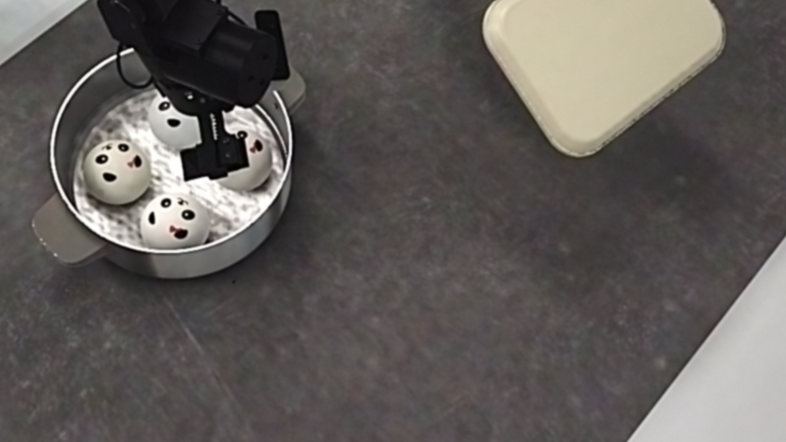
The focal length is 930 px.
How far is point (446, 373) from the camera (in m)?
0.93
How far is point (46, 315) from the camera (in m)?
0.93
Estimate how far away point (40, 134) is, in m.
1.01
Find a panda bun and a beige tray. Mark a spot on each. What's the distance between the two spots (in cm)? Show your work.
Panda bun: pixel (108, 163), depth ≈ 94.7 cm
Beige tray: pixel (555, 57), depth ≈ 86.3 cm
Offset in the image plane ≈ 44.7 cm
Depth offset = 94.7 - 86.3 = 8.4 cm
Straight-line distance = √(offset in the image plane² + depth offset²) = √(44.7² + 8.4²) = 45.5 cm
